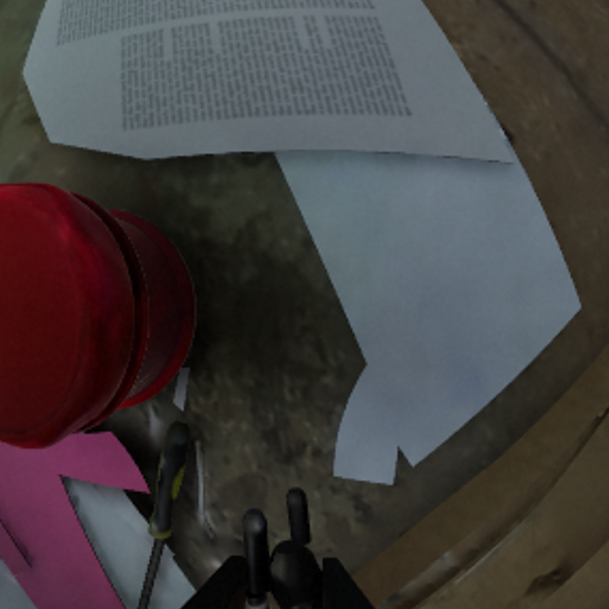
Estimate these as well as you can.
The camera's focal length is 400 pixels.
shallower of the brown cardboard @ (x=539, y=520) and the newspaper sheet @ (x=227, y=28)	the brown cardboard
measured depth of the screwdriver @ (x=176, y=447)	15.9 centimetres
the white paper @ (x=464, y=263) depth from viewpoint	17.1 centimetres
